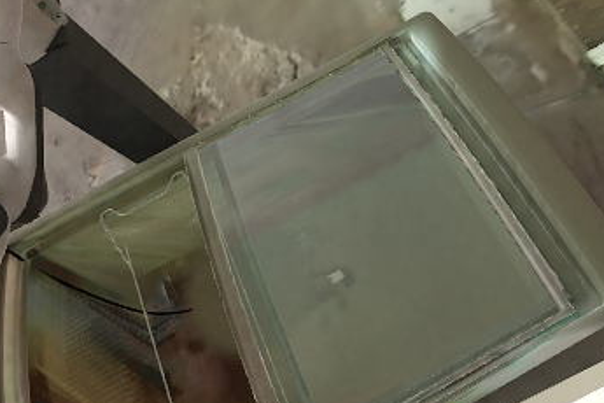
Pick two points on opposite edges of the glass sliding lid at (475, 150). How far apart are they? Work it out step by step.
Actual size ≈ 60.1 cm
Endpoints: (399, 40), (580, 299)
Size in the image = √((580 − 399)² + (299 − 40)²) = 316 px
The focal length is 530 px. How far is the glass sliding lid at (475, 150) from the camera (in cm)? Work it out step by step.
Depth = focal length × actual size / size in the image = 530 × 60.1 / 316 = 100.8 cm
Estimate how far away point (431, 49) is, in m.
1.060
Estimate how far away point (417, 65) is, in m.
1.068
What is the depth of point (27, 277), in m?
1.066
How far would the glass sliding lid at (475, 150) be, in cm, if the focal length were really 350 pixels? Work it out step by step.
Depth = focal length × actual size / size in the image = 350 × 60.1 / 316 = 66.6 cm
